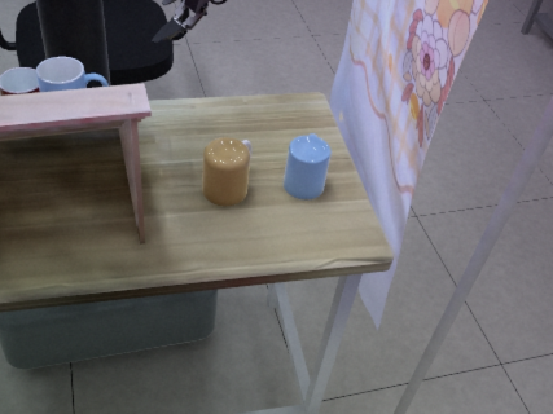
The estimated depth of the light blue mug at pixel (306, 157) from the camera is 1.2 m.
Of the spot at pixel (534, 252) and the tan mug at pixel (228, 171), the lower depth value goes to the tan mug at pixel (228, 171).
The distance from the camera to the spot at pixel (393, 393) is 1.8 m.
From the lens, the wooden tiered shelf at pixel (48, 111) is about 0.9 m away.
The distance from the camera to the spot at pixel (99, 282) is 1.0 m.
